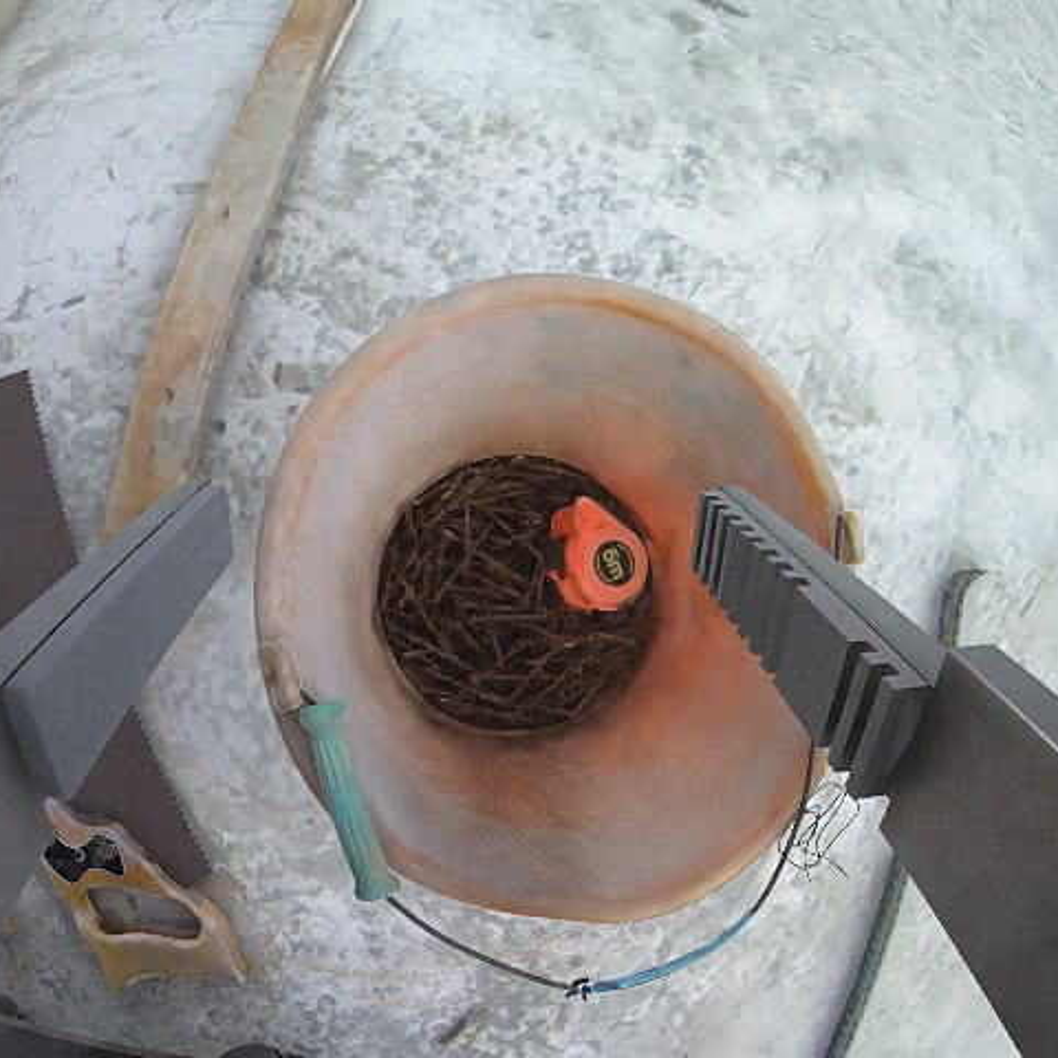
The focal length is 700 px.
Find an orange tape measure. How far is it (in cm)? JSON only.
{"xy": [589, 556], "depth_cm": 42.3}
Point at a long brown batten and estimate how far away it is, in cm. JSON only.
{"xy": [179, 426], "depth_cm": 42.0}
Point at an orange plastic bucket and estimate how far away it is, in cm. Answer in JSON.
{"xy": [519, 829], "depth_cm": 32.4}
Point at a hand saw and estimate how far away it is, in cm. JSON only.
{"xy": [111, 816], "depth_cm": 40.4}
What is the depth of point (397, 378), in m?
0.298
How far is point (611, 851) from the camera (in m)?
0.310
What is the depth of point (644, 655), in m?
0.456
